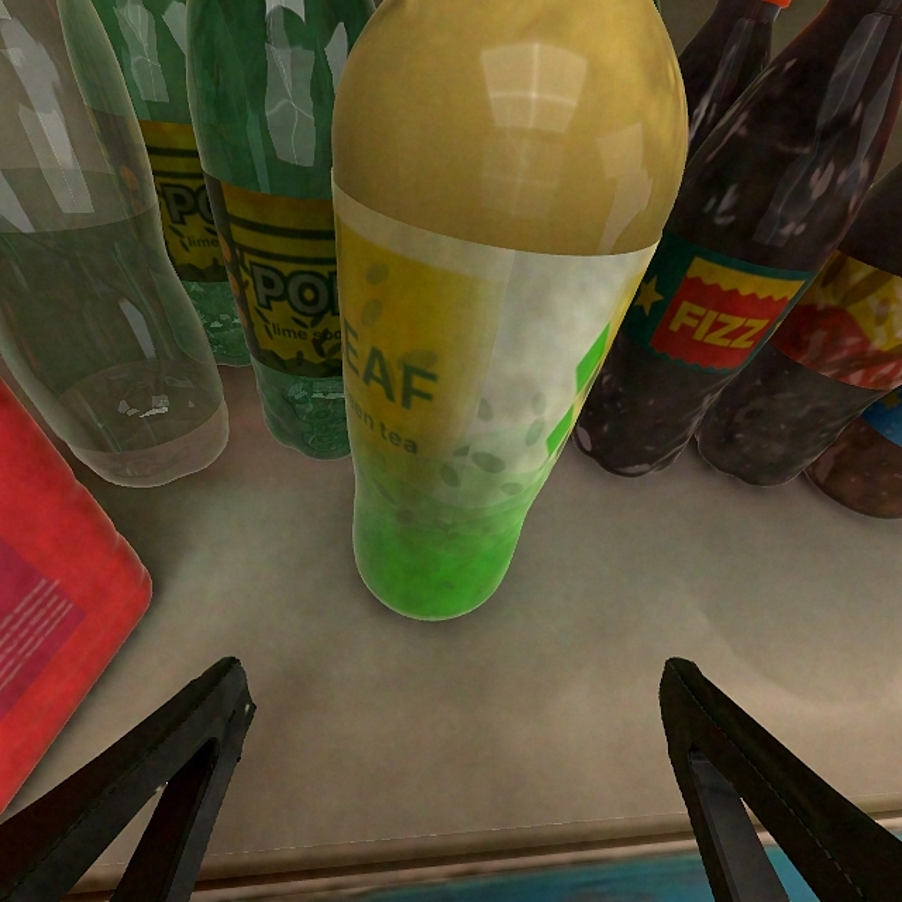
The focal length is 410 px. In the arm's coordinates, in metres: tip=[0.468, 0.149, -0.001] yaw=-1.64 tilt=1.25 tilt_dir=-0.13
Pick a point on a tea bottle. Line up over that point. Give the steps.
Tea bottle: pixel (498, 209)
Where the gripper would land: (422, 739)
Error right in the picture ≈ -0.004 m
Error up in the picture ≈ 0.036 m
Picture right, in the arm's axes = (cos(yaw), sin(yaw)) = (cos(-1.64), sin(-1.64)) = (-0.069, -0.998)
Picture up, in the arm's axes = (-sin(yaw), cos(yaw)) = (0.998, -0.069)
Move = error right × picture right + error up × picture up = -0.004 × (-0.069, -0.998) + 0.036 × (0.998, -0.069) = (0.036, 0.002) m
Target = tip + move = (0.468, 0.149) + (0.036, 0.002) = (0.504, 0.151) m
Distance to move = √(0.036² + 0.002²) = 0.036 m
Lined up to begin with (within 0.02 m)? 0.036 ≥ 0.02, so no
